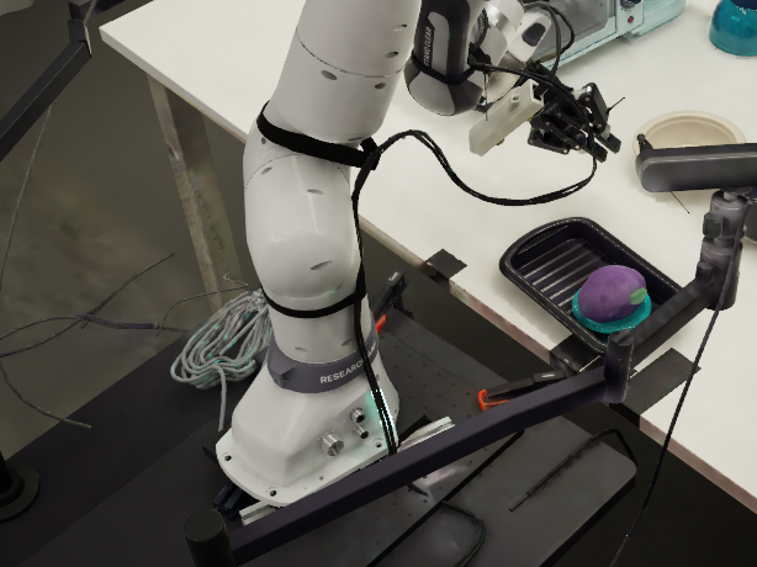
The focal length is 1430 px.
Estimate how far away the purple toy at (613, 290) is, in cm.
179.3
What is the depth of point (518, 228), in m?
1.95
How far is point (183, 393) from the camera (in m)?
1.82
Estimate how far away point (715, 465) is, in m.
1.63
